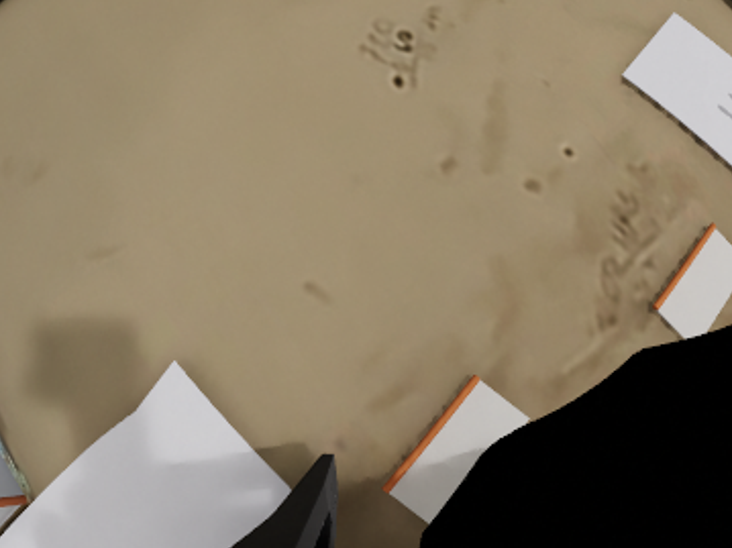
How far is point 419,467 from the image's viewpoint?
5.22 inches

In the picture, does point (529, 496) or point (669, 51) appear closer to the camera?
point (529, 496)

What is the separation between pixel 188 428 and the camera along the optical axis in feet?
0.451

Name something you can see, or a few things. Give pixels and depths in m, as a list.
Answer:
- small orange-edged strip (722, 267): 0.143 m

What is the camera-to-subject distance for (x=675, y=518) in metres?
0.017

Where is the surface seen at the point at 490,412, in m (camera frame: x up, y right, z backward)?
(-0.038, 0.034, -0.136)

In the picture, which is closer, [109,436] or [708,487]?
[708,487]

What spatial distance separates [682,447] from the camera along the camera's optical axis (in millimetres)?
17

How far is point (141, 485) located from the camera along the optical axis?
0.134 m

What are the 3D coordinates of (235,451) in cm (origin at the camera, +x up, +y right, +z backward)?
(-4.9, -3.7, -13.6)

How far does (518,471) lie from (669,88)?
0.197 metres

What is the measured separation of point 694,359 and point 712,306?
0.159 meters

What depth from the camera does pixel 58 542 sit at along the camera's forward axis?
0.130 meters

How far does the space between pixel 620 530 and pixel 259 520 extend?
134mm

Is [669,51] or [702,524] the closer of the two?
[702,524]

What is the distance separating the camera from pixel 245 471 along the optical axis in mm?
135

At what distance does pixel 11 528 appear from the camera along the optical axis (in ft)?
0.430
